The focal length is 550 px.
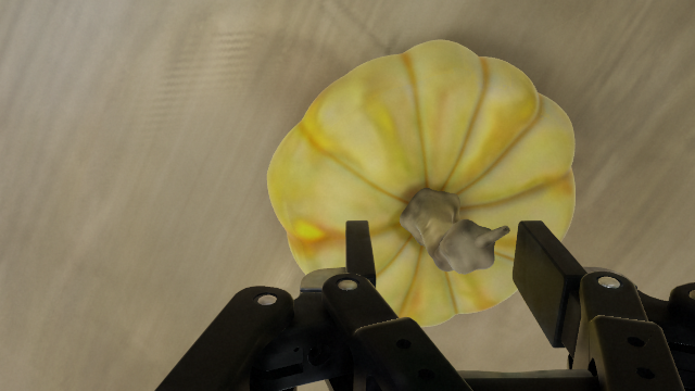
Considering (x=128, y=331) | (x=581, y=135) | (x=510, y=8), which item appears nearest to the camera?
(x=510, y=8)

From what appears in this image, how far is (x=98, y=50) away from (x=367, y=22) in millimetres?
124

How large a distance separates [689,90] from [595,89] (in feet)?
0.152

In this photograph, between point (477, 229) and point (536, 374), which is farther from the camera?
point (477, 229)

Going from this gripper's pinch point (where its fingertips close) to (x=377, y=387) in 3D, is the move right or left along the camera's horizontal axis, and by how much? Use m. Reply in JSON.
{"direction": "left", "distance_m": 0.024}

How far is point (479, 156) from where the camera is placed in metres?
0.206

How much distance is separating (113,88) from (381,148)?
5.42 inches

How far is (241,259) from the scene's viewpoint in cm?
29.4

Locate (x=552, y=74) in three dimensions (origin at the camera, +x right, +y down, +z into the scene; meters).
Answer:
(0.098, -0.058, 0.263)

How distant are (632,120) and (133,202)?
253 mm

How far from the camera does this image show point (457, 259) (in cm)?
15.7

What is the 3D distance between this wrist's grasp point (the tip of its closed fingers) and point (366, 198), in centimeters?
4.4

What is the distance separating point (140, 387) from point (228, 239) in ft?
0.367

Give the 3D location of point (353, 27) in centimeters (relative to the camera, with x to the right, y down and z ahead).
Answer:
(0.3, -7.7, 25.2)

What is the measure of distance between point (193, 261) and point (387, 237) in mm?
124

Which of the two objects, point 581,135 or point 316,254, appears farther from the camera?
point 581,135

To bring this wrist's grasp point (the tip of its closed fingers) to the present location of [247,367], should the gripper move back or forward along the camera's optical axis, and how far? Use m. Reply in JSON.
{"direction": "back", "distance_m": 0.072}

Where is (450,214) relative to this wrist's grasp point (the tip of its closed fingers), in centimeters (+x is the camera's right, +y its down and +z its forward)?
(0.9, -0.8, 3.2)

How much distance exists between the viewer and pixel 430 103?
0.203 meters

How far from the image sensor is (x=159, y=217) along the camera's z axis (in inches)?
11.17

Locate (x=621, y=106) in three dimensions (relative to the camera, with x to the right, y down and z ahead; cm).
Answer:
(13.4, -4.3, 27.0)

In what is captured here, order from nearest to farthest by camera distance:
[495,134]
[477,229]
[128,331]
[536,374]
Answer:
[536,374] → [477,229] → [495,134] → [128,331]

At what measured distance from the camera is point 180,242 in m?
0.289

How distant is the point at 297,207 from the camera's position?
21.6 centimetres

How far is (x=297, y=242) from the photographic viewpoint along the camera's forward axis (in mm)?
230

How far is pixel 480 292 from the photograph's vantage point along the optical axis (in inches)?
9.11
